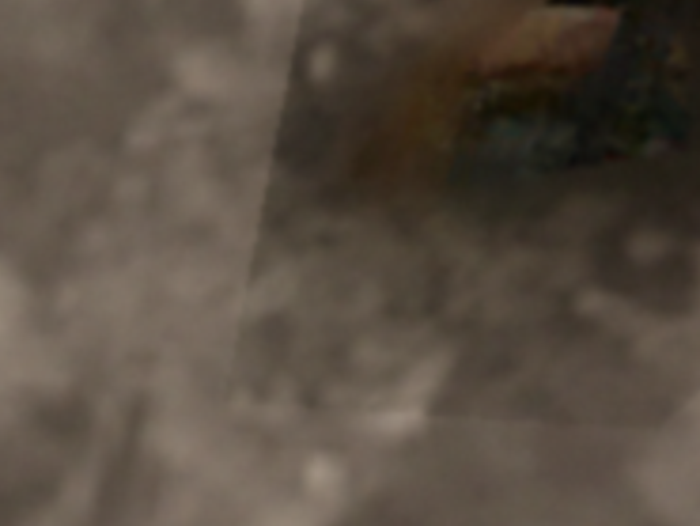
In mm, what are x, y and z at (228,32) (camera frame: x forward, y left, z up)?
(817, 58, 112)

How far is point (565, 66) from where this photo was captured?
0.752 m

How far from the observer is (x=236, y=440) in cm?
73.6

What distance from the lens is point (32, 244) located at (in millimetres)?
808

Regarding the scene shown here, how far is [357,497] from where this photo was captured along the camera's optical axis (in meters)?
0.709

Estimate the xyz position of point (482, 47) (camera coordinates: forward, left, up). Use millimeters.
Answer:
(770, -61, 99)

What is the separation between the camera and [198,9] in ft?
2.716

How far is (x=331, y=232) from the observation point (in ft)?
2.490

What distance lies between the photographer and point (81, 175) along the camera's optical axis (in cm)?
81.3

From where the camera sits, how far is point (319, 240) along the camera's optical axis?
2.492 feet

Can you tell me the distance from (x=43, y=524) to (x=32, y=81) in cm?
22.4

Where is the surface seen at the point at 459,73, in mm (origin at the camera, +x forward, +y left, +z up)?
(768, -50, 87)

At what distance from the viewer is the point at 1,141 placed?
0.835 metres
